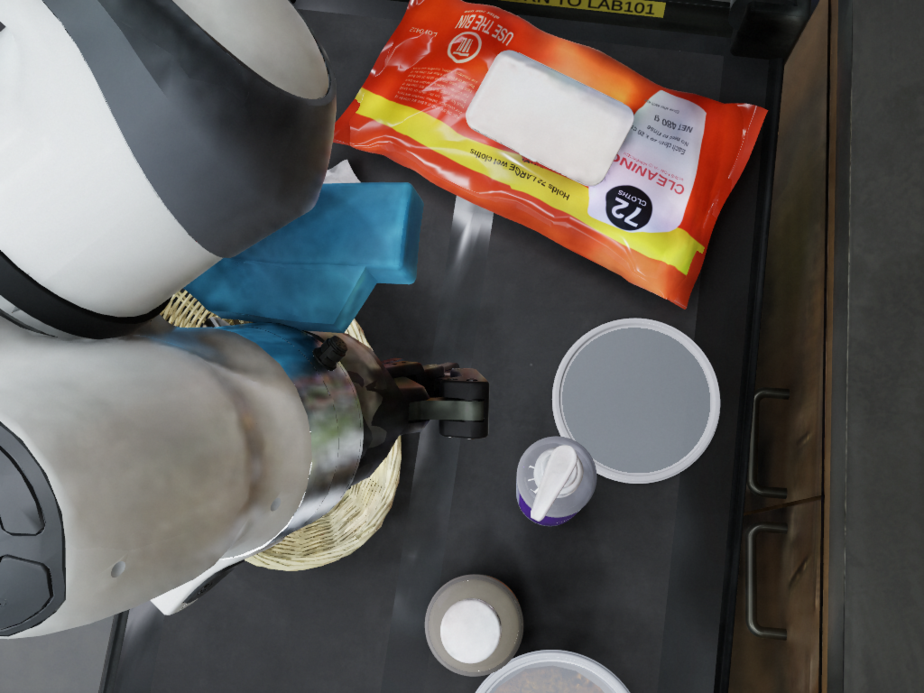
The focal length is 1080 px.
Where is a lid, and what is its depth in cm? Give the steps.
Position in the image: (669, 417)
Endpoints: (579, 339), (696, 459)
Span in pixels = sqrt((696 - 579)^2 + (459 - 339)^2) = 168 px
Actual span ≈ 11.9 cm
Depth = focal length * actual span / span in pixels = 1080 * 11.9 / 168 = 76.5 cm
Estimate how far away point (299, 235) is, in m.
0.44
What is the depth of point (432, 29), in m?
0.81
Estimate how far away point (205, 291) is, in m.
0.45
